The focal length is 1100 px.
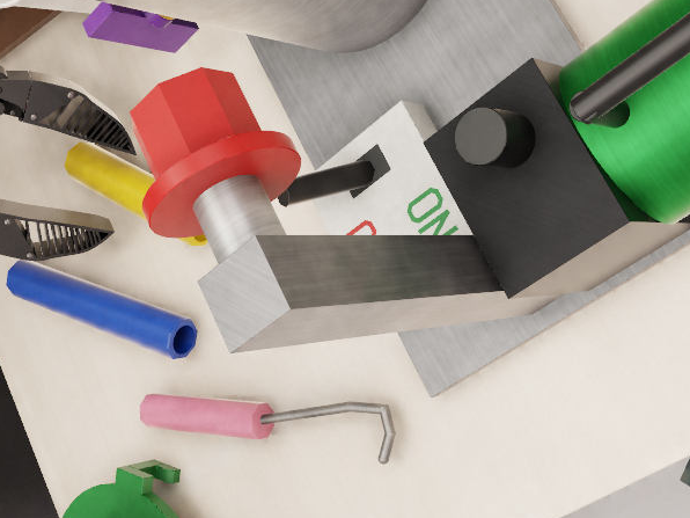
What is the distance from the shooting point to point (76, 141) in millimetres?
643

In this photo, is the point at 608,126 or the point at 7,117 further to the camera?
the point at 7,117

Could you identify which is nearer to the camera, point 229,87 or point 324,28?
point 229,87

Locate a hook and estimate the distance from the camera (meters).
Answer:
(252, 420), 0.545 meters

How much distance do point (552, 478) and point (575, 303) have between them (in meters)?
0.077

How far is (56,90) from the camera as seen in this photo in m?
0.550

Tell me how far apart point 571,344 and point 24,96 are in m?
0.293

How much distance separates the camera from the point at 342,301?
0.318 m

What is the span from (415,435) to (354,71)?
0.567 ft

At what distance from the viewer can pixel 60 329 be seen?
65.5cm

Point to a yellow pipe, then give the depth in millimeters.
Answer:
(118, 189), 591 millimeters

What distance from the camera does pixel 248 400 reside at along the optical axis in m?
0.570

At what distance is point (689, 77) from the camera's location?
36.0 centimetres

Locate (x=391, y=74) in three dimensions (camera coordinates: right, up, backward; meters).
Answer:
(0.021, 0.085, -0.508)

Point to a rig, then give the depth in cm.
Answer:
(448, 97), 49.2 cm

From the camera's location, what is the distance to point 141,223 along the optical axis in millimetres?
613

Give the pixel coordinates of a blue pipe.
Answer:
(89, 303)

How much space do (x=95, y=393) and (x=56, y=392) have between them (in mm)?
36

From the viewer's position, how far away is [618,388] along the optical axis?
1.496ft

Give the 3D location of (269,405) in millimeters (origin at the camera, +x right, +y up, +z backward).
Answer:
(-39, -75, -562)

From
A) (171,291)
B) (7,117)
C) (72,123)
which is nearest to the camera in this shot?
(72,123)
